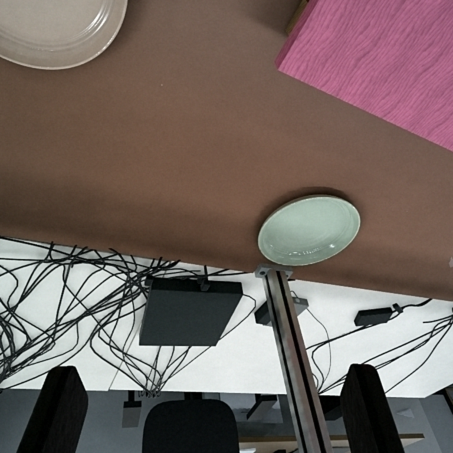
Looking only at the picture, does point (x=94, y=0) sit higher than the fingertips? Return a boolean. True
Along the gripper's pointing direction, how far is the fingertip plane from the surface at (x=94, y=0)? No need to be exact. About 17 inches
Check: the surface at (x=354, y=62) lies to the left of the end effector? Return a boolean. False
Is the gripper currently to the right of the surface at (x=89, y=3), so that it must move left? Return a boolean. True
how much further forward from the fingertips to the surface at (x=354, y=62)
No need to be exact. About 15 inches
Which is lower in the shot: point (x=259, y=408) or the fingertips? Point (x=259, y=408)
